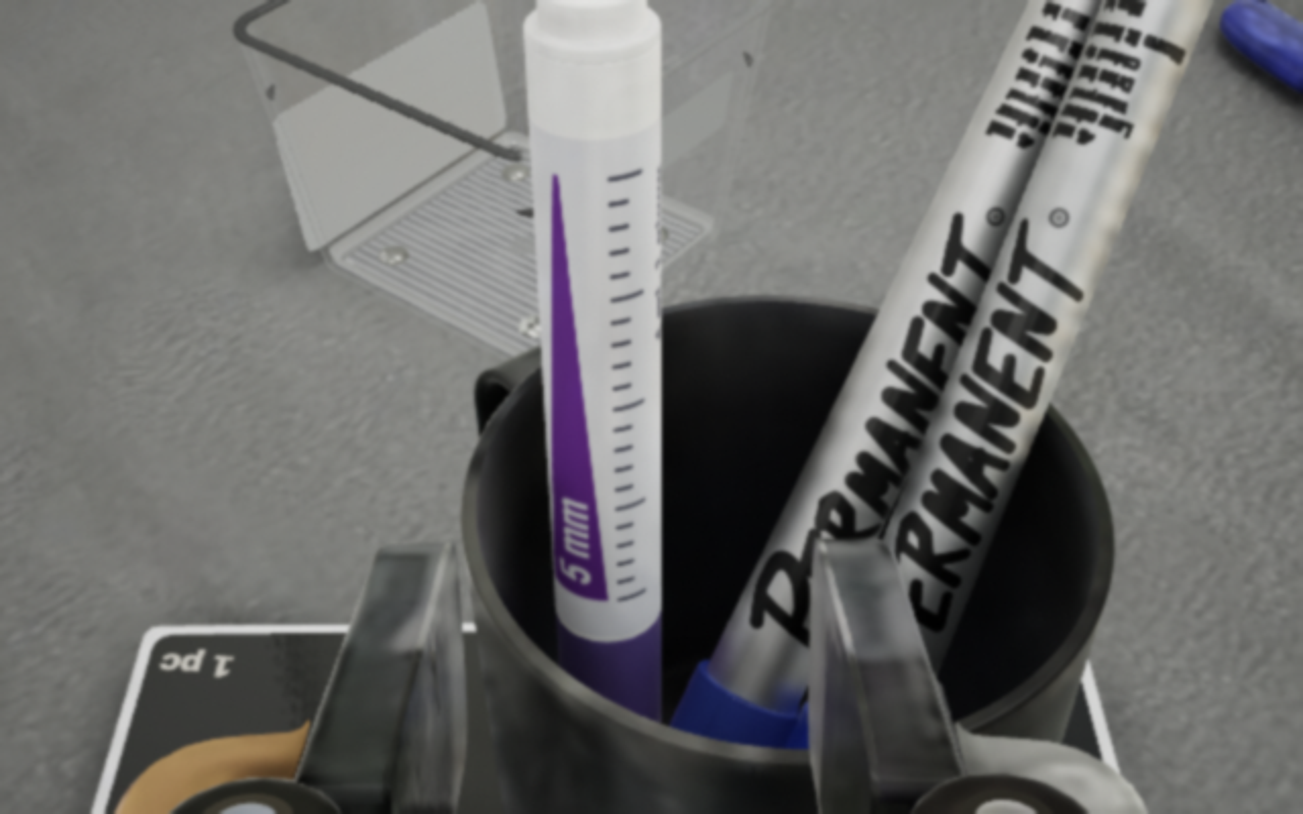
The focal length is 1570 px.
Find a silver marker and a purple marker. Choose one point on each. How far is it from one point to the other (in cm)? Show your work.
Silver marker: at (970, 462), depth ≈ 20.4 cm
Purple marker: at (591, 318), depth ≈ 18.7 cm
Offset across the image ≈ 5.2 cm
Depth offset = 20.4 − 18.7 = 1.7 cm
Total distance = √(offset across the image² + depth offset²) = √(5.2² + 1.7²) = 5.5 cm
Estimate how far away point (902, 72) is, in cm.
51.7
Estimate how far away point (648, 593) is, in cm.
21.6
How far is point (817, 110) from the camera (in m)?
0.50
